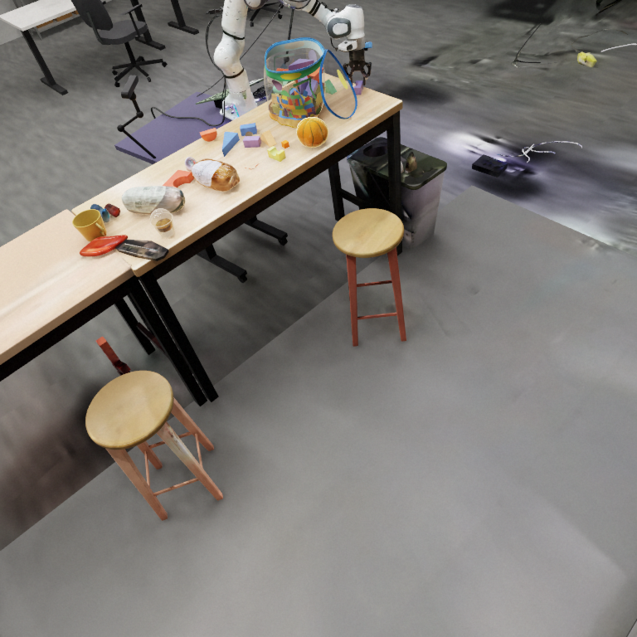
Along the camera's viewing axis, the wrapped loaf located at column 173, row 197 is 2.1 metres out.
Depth-wise, of the spot at pixel column 182, row 284 and the toy bag located at column 279, row 87, the nearer is the toy bag located at column 279, row 87.
The distance between the lens and the stool located at column 133, row 420 is 1.9 metres.
Relative to the camera, the spot at pixel column 579, row 245 sits at a depth of 3.1 metres.
